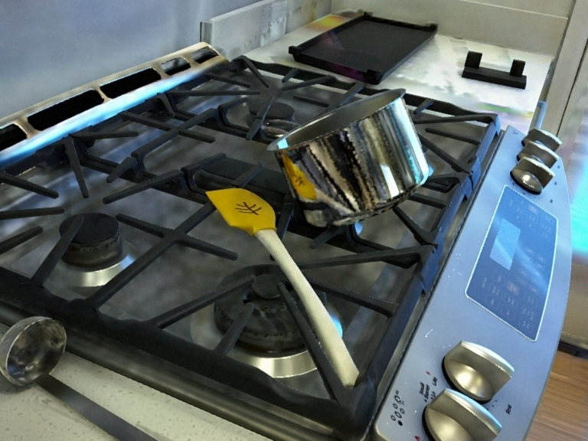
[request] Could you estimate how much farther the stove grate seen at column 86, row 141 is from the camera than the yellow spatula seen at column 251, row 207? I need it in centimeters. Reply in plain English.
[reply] 13.9 cm, approximately.
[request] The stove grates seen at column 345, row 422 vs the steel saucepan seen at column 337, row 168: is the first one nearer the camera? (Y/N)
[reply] Y
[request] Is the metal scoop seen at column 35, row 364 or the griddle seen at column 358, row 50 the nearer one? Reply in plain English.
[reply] Should be the metal scoop.
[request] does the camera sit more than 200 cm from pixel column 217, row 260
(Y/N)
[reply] N
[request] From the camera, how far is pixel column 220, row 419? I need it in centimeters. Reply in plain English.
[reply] Depth: 52.0 cm.
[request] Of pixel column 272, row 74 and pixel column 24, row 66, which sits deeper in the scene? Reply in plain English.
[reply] Pixel column 272, row 74 lies farther out.
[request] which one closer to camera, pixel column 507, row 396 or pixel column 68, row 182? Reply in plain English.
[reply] Pretty sure it's pixel column 507, row 396.
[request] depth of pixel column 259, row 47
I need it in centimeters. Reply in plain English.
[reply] 146.6 cm from the camera.
